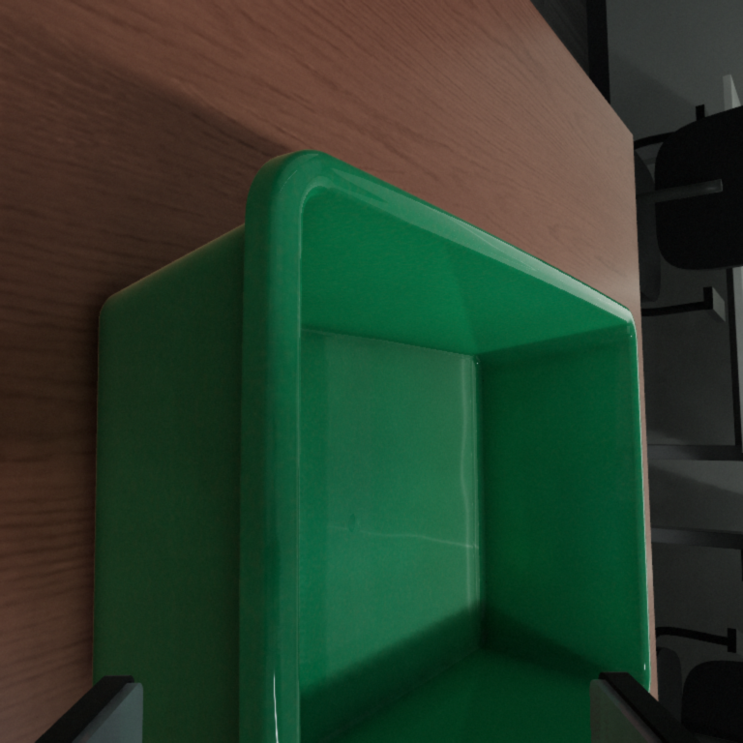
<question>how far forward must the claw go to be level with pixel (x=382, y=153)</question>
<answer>roughly 0.310 meters</answer>
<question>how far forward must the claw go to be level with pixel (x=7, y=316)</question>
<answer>roughly 0.102 meters</answer>
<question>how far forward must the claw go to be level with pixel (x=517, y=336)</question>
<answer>roughly 0.352 meters</answer>
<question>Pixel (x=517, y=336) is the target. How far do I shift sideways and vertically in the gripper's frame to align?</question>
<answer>right 0.110 meters, up 0.127 meters</answer>
